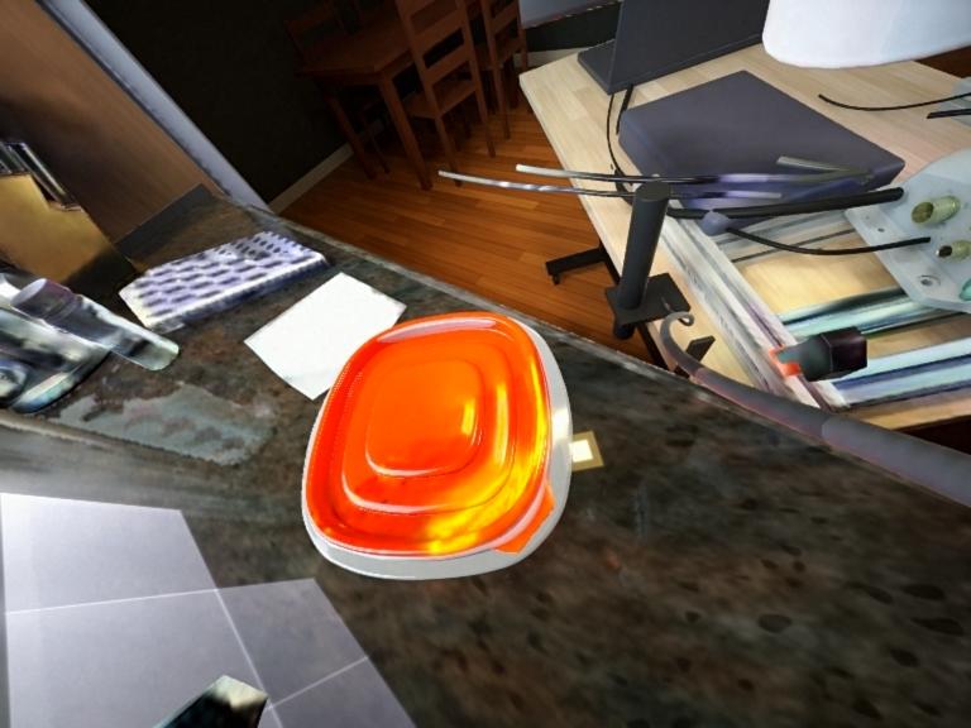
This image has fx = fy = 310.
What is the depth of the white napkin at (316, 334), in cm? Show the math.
Physical size ≈ 15.7 cm
Edge pixels: (278, 374), (366, 285)
Size in pixels = √((366 - 278)² + (374 - 285)²) = 125 px
Depth = focal length · physical size / size in pixels = 310 · 15.7 / 125 = 38.9 cm
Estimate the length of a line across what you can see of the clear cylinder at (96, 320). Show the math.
Physical size ≈ 4.6 cm
Edge pixels: (87, 341), (102, 307)
Size in pixels = √((102 - 87)² + (341 - 307)²) = 37 px
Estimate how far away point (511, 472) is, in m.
0.17
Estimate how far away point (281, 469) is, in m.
0.31
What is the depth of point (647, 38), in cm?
64.5
